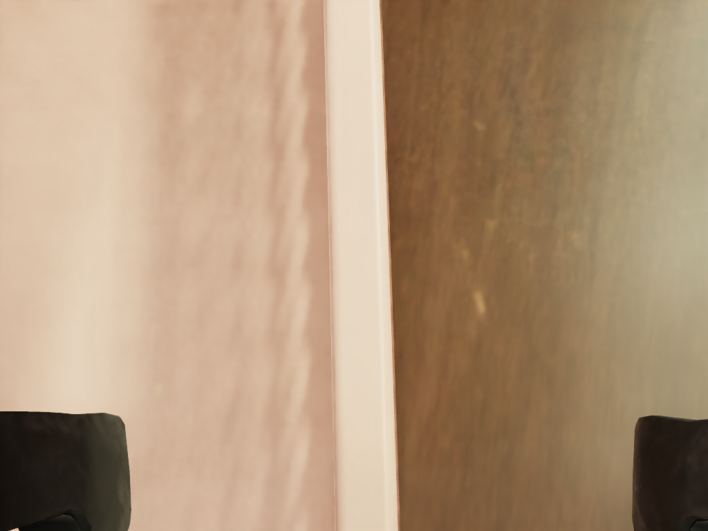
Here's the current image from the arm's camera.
Seen from the camera, the spot at (458, 464) lies at a depth of one hundred forty-six millimetres.
The estimated depth of the spot at (284, 399) from the camera is one hundred forty-eight millimetres.
Looking through the camera, the spot at (128, 227) is about one hundred fifty-six millimetres away.
The spot at (142, 429) has a depth from the camera of one hundred forty-nine millimetres.
